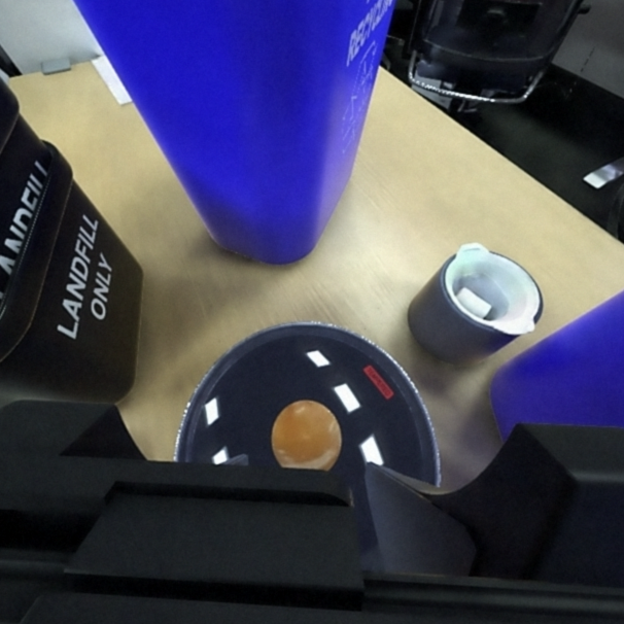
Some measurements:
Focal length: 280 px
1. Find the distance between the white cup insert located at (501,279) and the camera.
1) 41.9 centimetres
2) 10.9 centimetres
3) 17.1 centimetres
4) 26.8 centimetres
4
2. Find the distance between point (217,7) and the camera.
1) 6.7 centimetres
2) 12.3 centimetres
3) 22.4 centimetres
2
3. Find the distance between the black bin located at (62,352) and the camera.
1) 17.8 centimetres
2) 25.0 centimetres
1
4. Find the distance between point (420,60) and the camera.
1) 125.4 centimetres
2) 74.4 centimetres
1
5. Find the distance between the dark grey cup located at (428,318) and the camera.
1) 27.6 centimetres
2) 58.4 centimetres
1
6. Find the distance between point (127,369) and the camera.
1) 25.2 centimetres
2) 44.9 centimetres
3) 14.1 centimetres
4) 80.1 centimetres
1
